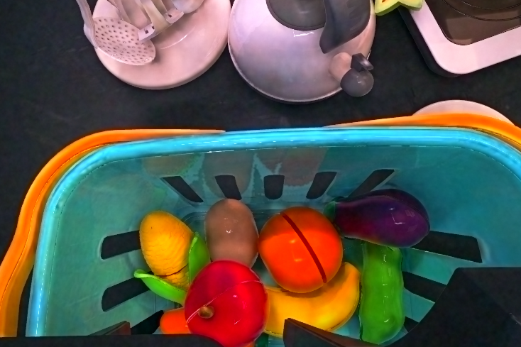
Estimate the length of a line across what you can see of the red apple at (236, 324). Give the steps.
Actual size ≈ 3.3 cm
Endpoints: (218, 295), (249, 344)
Size in pixels = √((249 - 218)² + (344 - 295)²) = 58 px
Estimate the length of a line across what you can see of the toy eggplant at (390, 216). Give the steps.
Actual size ≈ 6.8 cm
Endpoints: (324, 206), (429, 223)
Size in pixels = √((429 - 324)² + (223 - 206)²) = 106 px
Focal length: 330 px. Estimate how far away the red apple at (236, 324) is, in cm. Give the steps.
Distance = focal length · actual size / size in pixels = 330 · 3.3 / 58 = 18.8 cm
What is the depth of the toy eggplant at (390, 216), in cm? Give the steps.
Distance = focal length · actual size / size in pixels = 330 · 6.8 / 106 = 21.2 cm
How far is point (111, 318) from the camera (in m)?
0.20
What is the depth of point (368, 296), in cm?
22.8
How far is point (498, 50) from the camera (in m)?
0.24
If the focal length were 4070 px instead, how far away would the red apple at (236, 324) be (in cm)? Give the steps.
Distance = focal length · actual size / size in pixels = 4070 · 3.3 / 58 = 231.6 cm
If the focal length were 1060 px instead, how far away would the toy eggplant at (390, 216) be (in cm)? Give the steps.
Distance = focal length · actual size / size in pixels = 1060 · 6.8 / 106 = 68.0 cm
